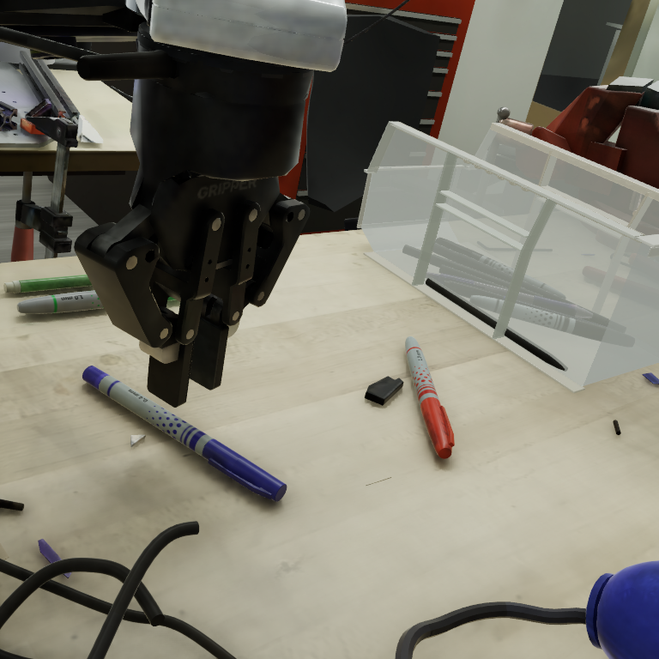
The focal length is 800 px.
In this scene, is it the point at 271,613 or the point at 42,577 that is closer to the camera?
the point at 42,577

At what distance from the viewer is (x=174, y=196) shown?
13.29 inches

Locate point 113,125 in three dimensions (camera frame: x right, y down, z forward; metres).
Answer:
(-0.269, -0.254, 1.002)

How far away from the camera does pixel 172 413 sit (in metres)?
0.43

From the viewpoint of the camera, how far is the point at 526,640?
356 millimetres

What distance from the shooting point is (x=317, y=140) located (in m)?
1.87

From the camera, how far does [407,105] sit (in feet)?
6.89

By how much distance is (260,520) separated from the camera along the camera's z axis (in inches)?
15.34

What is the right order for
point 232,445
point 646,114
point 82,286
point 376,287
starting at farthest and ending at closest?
point 646,114 → point 376,287 → point 82,286 → point 232,445

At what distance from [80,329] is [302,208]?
7.26 inches

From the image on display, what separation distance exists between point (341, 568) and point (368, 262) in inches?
15.10

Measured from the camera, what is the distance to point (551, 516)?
1.443 ft

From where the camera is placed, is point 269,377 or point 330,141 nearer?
point 269,377

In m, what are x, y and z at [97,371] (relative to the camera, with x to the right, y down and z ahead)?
(-0.131, 0.024, 0.454)

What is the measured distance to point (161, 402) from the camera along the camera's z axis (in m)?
0.46

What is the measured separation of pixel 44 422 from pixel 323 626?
0.608 ft

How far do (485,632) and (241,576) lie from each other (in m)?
0.11

